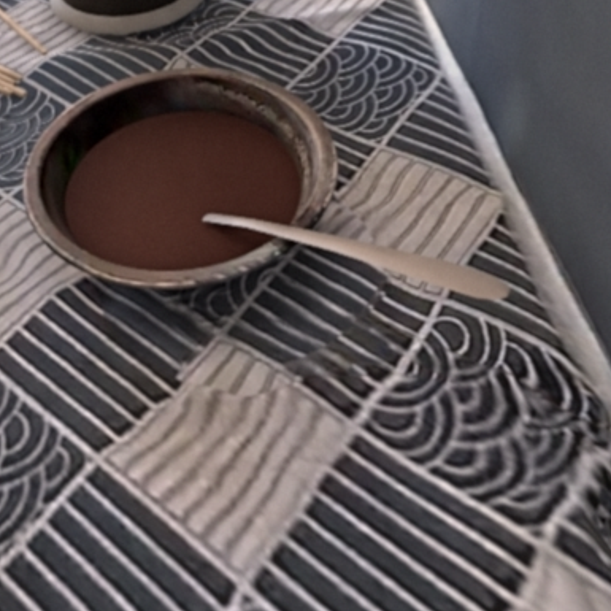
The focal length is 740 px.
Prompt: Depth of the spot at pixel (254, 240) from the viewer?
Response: About 35.3 cm

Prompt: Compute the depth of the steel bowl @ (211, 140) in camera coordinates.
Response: About 39.4 cm

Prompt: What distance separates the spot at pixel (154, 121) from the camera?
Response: About 40.3 cm

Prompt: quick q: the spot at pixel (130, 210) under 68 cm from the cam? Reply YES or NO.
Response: YES

